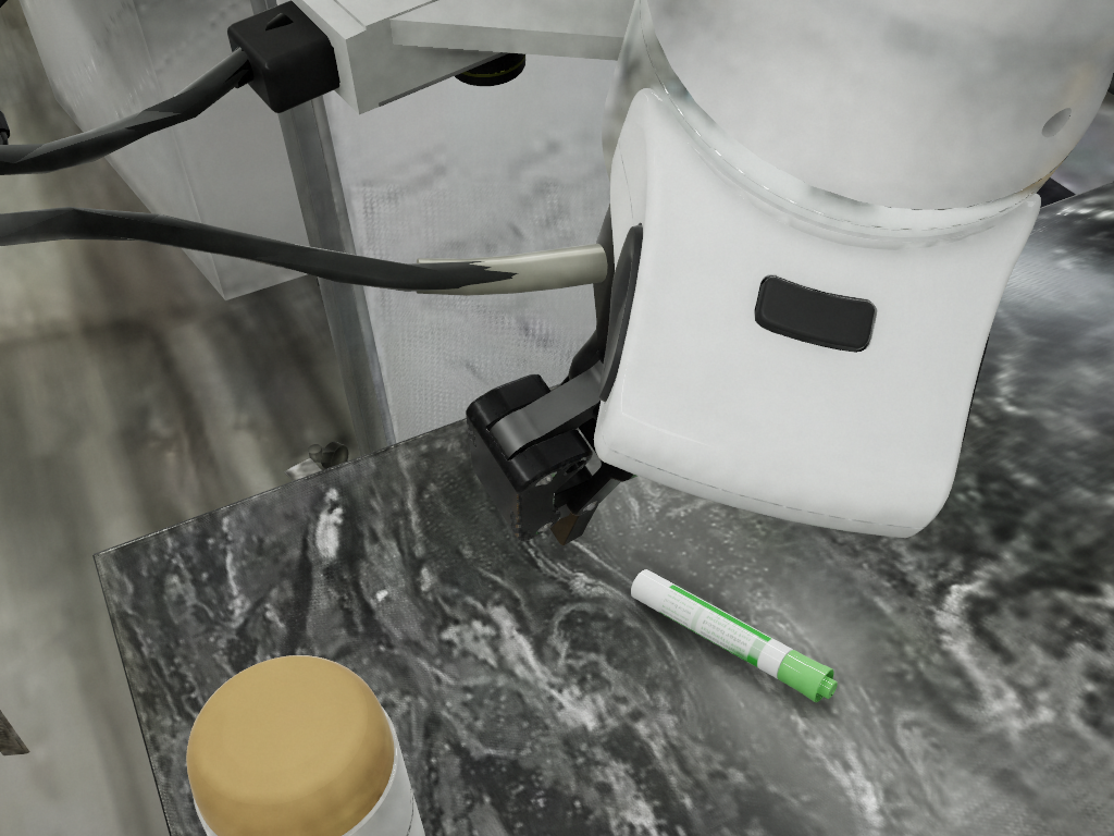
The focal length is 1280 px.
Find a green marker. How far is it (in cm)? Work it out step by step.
Pixel: (691, 617)
Opposite edges: (634, 580), (782, 662)
Span in pixels = sqrt((782 - 634)**2 + (662 - 580)**2) = 169 px
Physical span ~ 9.2 cm
Depth = focal length * physical span / span in pixels = 1280 * 9.2 / 169 = 69.7 cm
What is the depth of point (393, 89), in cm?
28.1
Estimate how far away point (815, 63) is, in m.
0.201
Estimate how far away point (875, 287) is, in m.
0.227
